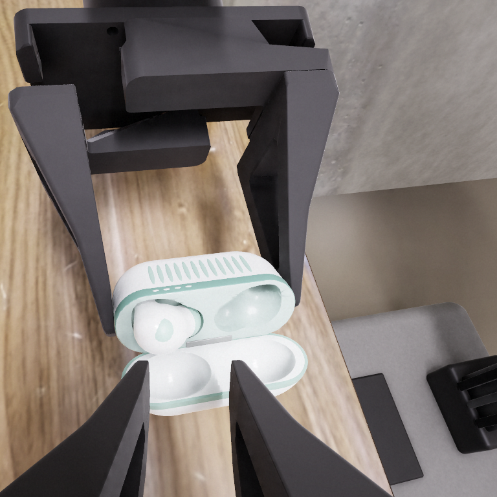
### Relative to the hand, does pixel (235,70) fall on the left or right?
Right.

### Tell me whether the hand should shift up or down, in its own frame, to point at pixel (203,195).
Down.

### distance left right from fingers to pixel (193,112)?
Right: 2 mm.

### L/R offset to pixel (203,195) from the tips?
Right: 9 mm.

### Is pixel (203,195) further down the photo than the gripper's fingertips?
No.

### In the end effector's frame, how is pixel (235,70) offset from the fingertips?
Right: 15 mm; up: 69 mm; forward: 66 mm.

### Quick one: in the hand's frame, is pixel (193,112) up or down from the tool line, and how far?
Up: 48 mm.

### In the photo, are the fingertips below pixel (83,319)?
Yes.

